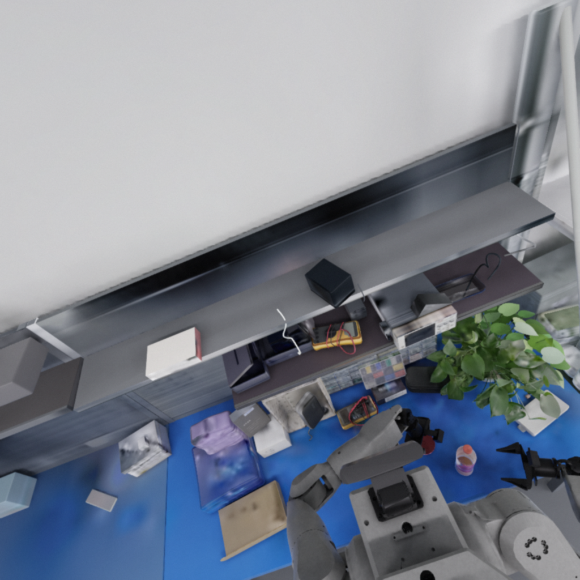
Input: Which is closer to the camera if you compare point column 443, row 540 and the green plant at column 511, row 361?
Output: point column 443, row 540
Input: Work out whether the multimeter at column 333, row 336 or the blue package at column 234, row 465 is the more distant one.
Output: the blue package
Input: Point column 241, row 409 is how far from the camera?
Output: 1.42 m
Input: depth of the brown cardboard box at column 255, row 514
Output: 1.35 m
